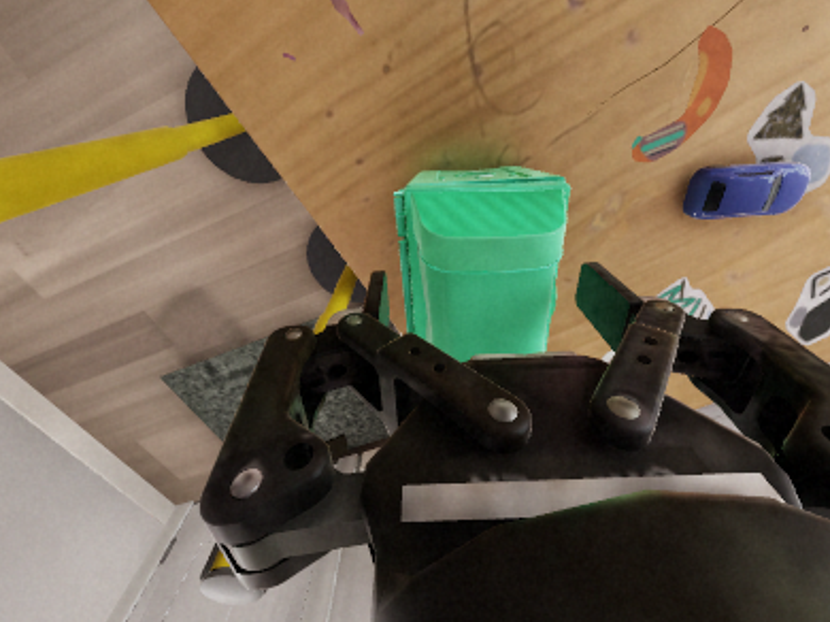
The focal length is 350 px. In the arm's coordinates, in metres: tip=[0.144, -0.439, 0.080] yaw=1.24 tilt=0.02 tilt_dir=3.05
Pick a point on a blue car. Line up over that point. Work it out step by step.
Blue car: pixel (790, 179)
Spot straight below the gripper: (463, 222)
Error right in the image ≈ 0.193 m
Error up in the image ≈ 0.020 m
Image right, in the arm's axes = (cos(yaw), sin(yaw)) = (cos(1.24), sin(1.24)) = (0.325, 0.946)
Image up, in the arm's axes = (-sin(yaw), cos(yaw)) = (-0.946, 0.325)
Move = error right · image right + error up · image up = 0.193 · (0.325, 0.946) + 0.020 · (-0.946, 0.325) = (0.044, 0.189) m
New position = tip + move = (0.144, -0.439) + (0.044, 0.189) = (0.188, -0.250) m
Length of the move = √(0.044² + 0.189²) = 0.194 m
Already lined up (within 0.02 m)? 0.194 ≥ 0.02, so no
